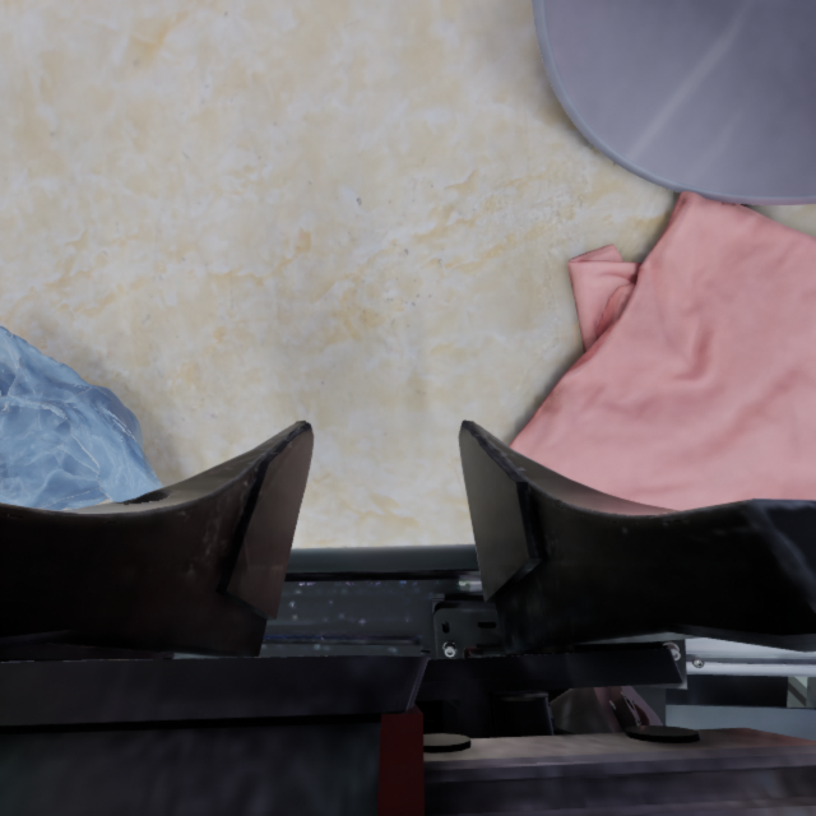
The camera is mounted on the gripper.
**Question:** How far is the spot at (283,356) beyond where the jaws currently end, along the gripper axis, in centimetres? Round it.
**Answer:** Measured along the approach axis, the fingertips are short of the spot at (283,356) by 15 cm.

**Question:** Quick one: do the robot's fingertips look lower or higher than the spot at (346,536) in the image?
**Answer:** In the image, the robot's fingertips appear higher than the spot at (346,536).

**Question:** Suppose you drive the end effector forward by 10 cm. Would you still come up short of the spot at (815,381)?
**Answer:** no

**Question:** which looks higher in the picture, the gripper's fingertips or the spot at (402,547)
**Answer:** The gripper's fingertips are higher in the picture.

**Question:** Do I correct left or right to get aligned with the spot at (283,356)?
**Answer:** For alignment with the spot at (283,356), the direction of travel is left.

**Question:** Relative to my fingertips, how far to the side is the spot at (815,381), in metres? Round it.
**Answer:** The arm's lateral step to align the jaws with the spot at (815,381) is 0.30 m to the right.

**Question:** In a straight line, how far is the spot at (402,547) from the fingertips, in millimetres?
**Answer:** Measured from the fingertips, the spot at (402,547) is 228 mm away.

